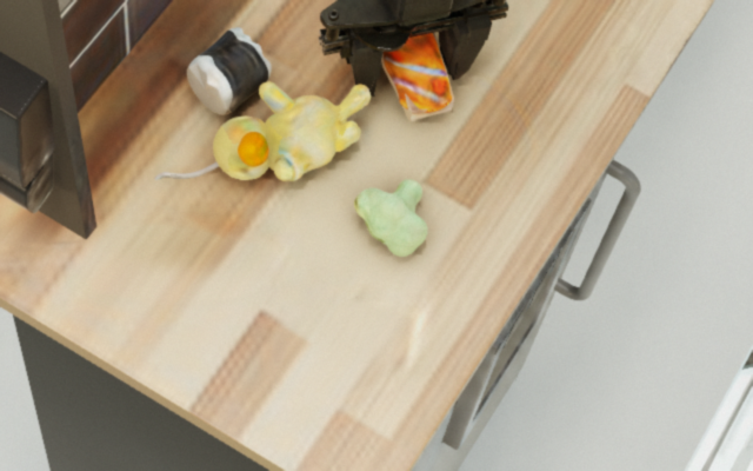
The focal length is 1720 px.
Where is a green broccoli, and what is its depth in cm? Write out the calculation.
Location: (398, 220)
Endpoints: (387, 192), (402, 256)
Size in pixels = sqrt((402 - 387)**2 + (256 - 192)**2) = 66 px
Real size ~ 3.4 cm
Depth = focal length * real size / size in pixels = 1720 * 3.4 / 66 = 88.6 cm
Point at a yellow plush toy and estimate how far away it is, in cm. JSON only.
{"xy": [312, 121], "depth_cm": 86.9}
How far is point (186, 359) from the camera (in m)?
0.84
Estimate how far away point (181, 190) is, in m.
0.88
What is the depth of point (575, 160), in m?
0.91
